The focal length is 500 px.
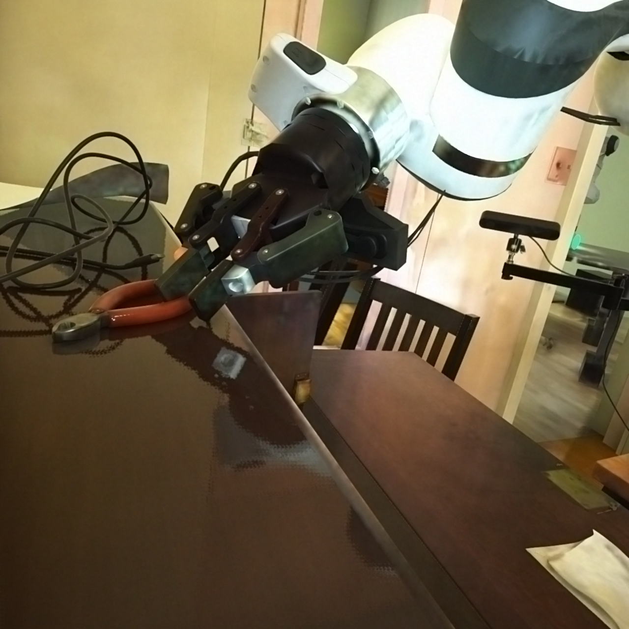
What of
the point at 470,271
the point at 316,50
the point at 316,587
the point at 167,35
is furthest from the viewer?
the point at 470,271

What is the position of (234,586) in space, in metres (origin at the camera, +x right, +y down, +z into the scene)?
(-0.022, 0.074, 0.135)

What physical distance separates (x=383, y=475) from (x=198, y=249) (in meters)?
0.413

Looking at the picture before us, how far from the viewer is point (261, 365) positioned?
0.894ft

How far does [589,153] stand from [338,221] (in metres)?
1.660

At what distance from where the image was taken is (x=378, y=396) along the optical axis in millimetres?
846

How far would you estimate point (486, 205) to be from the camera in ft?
5.272

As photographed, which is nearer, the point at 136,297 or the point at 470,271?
the point at 136,297

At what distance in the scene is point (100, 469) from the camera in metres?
0.172

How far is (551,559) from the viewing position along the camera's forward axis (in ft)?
1.747

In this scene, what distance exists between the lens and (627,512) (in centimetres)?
65.6

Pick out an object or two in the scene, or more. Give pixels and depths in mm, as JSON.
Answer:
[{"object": "black cable", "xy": [16, 241], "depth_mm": 354}, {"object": "crumpled paper", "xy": [596, 563], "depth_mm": 541}, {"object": "dark wooden chair", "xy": [455, 324], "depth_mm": 1246}]

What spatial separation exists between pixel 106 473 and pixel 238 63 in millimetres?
1205

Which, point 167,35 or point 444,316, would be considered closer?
point 167,35

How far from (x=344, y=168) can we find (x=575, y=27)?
0.167 meters

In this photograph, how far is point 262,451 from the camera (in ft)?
0.646

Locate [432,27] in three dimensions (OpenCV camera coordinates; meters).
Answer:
(0.101, -0.247, 0.431)

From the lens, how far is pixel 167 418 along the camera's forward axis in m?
0.208
